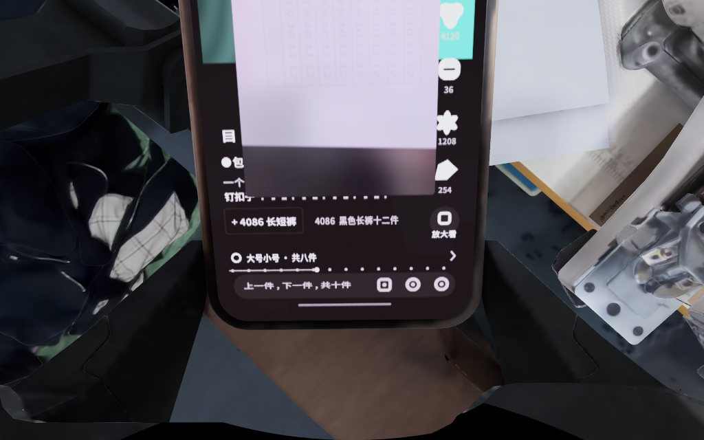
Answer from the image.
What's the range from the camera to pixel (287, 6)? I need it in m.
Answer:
~0.108 m
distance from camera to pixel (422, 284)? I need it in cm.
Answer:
~12.4 cm
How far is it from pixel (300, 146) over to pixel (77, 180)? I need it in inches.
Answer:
~45.5 in
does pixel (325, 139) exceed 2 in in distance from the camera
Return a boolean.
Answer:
true
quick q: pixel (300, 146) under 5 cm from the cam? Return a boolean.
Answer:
false
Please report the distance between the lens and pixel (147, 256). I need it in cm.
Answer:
~112.6 cm
